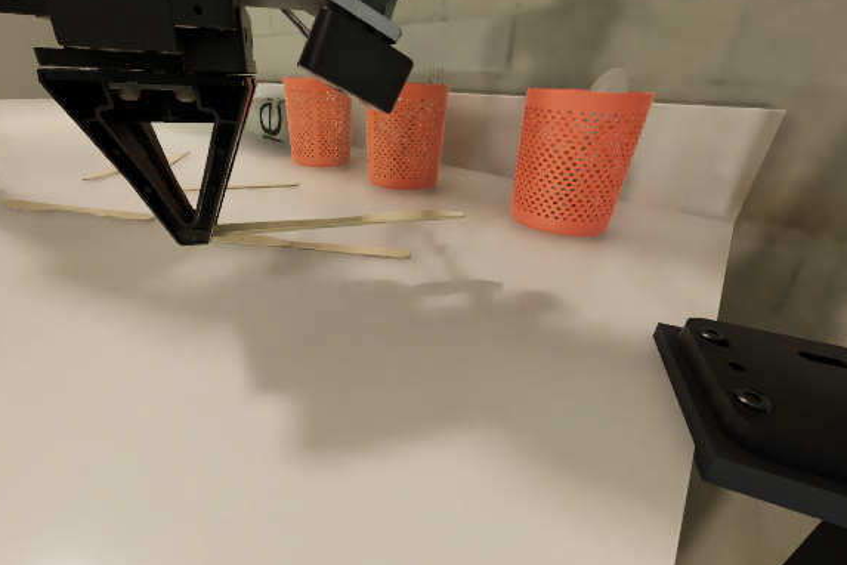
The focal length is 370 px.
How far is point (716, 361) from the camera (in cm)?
14.6
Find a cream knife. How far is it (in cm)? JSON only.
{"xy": [73, 210], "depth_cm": 31.9}
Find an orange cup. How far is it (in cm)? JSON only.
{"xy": [416, 92], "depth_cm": 37.0}
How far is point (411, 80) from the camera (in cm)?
57.0
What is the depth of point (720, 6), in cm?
33.2
